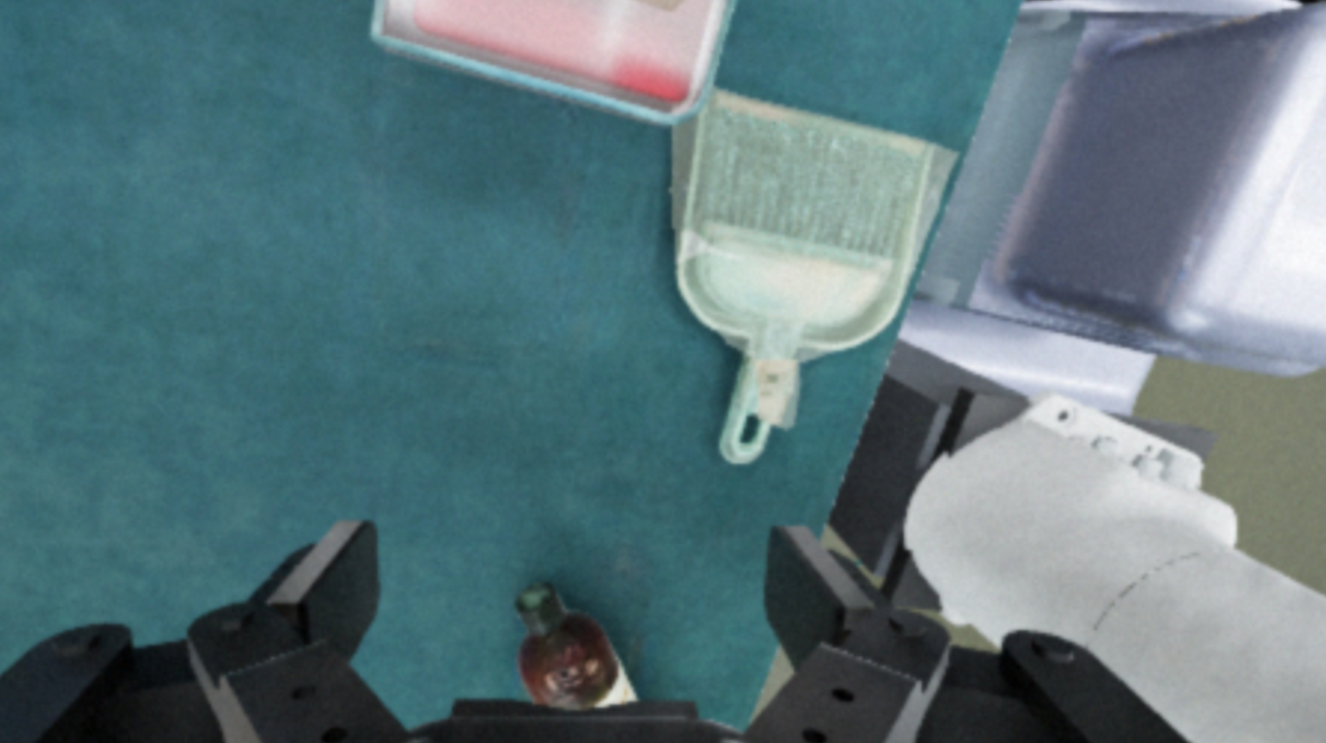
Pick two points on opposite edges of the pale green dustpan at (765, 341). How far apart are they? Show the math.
Real span ~ 20.8 cm
Endpoints: (735, 463), (822, 116)
Apparent span = sqrt((822 - 735)**2 + (463 - 116)**2) = 358 px
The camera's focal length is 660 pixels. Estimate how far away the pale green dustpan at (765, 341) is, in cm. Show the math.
Depth = focal length * real span / apparent span = 660 * 20.8 / 358 = 38.3 cm
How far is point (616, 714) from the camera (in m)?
0.08
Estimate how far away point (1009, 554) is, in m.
0.40
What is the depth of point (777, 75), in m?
0.37
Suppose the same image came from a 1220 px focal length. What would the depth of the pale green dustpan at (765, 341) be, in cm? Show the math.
Depth = focal length * real span / apparent span = 1220 * 20.8 / 358 = 70.9 cm
